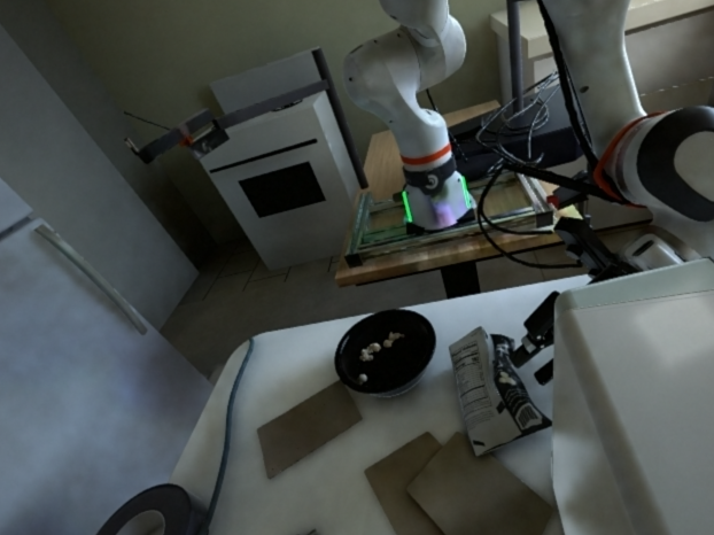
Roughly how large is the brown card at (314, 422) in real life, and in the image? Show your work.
Real span: about 16.4 cm
Edges: (263, 454), (353, 400)
Span in pixels = sqrt((353 - 263)^2 + (454 - 400)^2) = 105 px
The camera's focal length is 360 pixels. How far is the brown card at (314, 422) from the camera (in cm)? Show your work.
Depth = focal length * real span / span in pixels = 360 * 16.4 / 105 = 56.2 cm
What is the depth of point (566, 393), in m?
0.250
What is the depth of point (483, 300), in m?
0.711
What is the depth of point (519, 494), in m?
0.440
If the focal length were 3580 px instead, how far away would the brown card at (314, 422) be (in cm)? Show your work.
Depth = focal length * real span / span in pixels = 3580 * 16.4 / 105 = 559.2 cm
